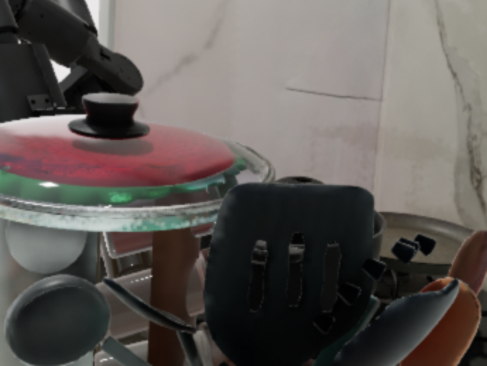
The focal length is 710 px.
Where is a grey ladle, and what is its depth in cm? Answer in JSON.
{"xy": [64, 338], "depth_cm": 42.5}
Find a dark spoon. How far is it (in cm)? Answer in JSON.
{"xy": [395, 331], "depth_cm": 32.1}
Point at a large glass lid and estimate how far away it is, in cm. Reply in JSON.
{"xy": [120, 191], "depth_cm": 40.9}
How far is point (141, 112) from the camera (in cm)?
188.9
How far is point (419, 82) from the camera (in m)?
1.195
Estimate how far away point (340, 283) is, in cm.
34.2
